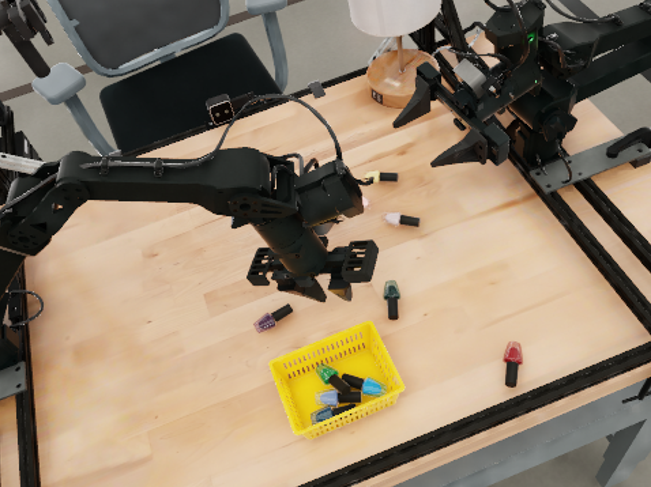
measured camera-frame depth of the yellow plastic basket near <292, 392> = 91 cm.
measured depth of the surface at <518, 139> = 106 cm.
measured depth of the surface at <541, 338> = 91 cm.
